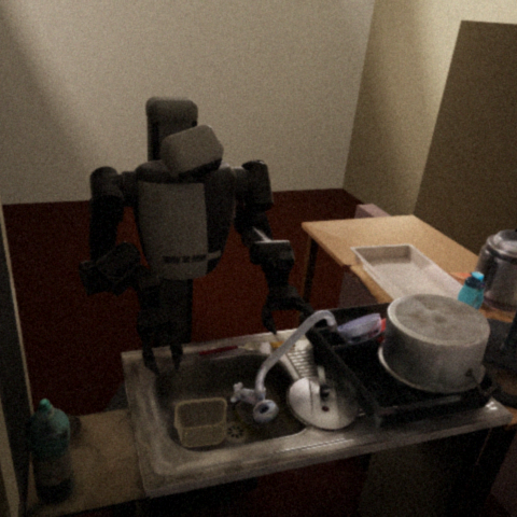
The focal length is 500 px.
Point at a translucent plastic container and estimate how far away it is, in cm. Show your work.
Location: (203, 414)
Edges: (200, 399), (200, 445)
Apparent size = 445 - 399 = 46 px
Actual size ~ 13.1 cm
Distance = focal length * actual size / apparent size = 500 * 13.1 / 46 = 142.4 cm
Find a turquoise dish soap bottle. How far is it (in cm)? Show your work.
Location: (46, 456)
Edges: (32, 458), (70, 455)
Apparent size = sqrt((70 - 32)**2 + (458 - 455)**2) = 38 px
Actual size ~ 7.5 cm
Distance = focal length * actual size / apparent size = 500 * 7.5 / 38 = 98.7 cm
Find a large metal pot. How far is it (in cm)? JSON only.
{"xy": [447, 350], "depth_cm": 126.1}
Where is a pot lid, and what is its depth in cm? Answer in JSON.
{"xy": [325, 410], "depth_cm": 132.6}
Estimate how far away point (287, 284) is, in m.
1.486
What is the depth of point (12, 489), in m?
1.410
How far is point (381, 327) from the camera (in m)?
1.622
